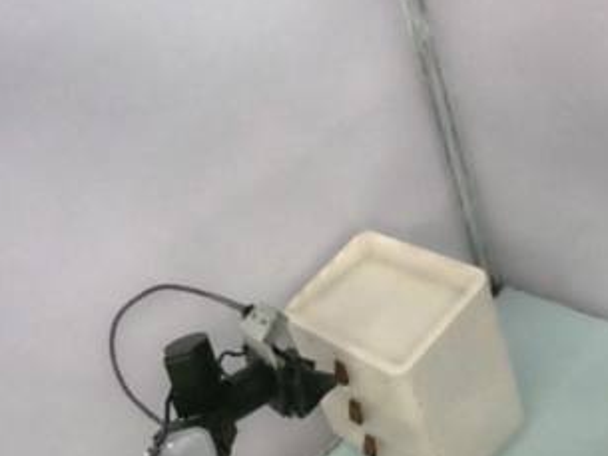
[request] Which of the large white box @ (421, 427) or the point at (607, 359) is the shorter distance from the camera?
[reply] The large white box @ (421, 427)
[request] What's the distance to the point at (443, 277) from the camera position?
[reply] 116.6 cm
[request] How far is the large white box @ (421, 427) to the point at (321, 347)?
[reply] 18.5 cm
